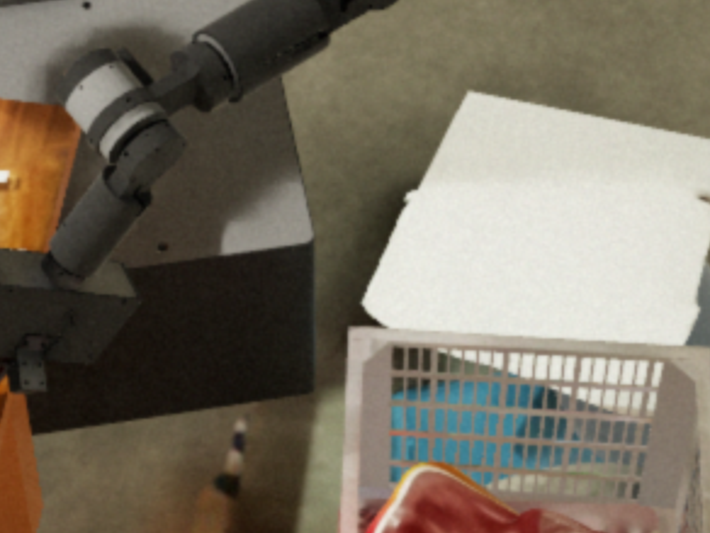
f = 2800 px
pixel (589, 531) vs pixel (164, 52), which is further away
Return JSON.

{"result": "pixel (164, 52)"}

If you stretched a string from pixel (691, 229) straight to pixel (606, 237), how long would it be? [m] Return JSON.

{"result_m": 0.08}

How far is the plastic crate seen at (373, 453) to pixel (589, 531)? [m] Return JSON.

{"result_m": 0.38}

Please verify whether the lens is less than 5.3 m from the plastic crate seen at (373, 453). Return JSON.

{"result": true}

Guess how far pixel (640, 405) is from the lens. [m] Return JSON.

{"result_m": 2.57}

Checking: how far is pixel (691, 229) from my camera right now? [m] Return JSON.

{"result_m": 2.73}

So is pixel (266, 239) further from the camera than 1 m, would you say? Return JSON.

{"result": true}

